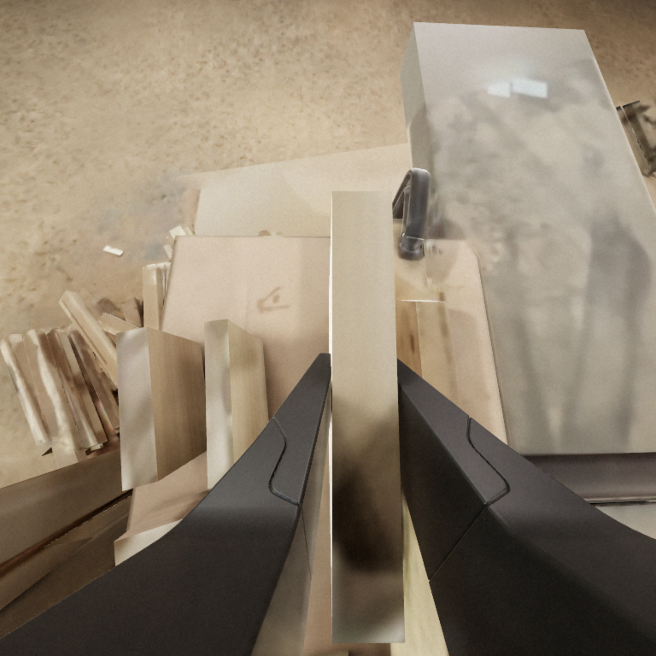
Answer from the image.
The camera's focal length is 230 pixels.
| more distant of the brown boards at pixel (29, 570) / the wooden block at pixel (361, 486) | The brown boards |
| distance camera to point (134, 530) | 0.18 metres |
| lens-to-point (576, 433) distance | 0.26 metres |
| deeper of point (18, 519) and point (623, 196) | Point (18, 519) |
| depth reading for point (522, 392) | 0.27 metres |
